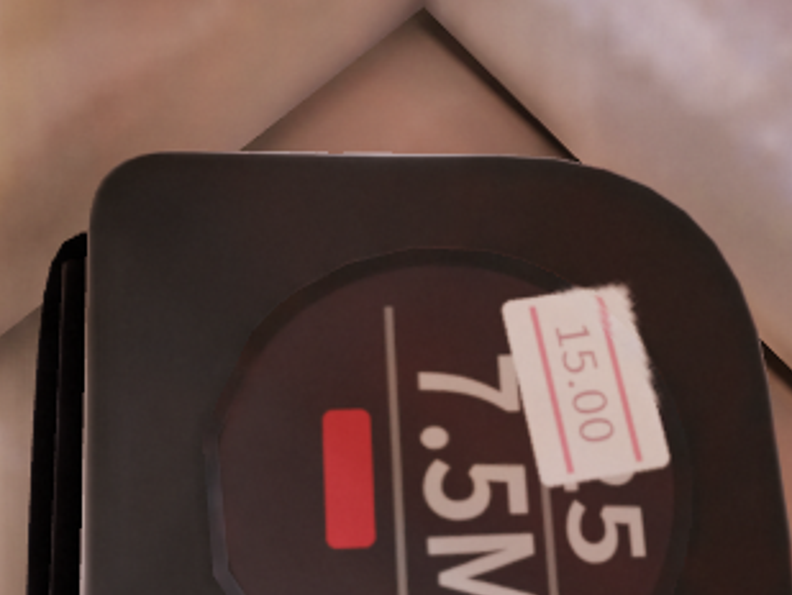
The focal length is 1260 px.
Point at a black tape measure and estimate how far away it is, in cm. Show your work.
Position in the image: (313, 557)
Endpoints: (31, 497), (784, 497)
Apparent size = 784 - 31 = 753 px
Real size ≈ 8.7 cm
Depth = focal length * real size / apparent size = 1260 * 8.7 / 753 = 14.6 cm
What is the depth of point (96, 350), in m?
0.14
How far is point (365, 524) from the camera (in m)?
0.13
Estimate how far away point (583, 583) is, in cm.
13.6
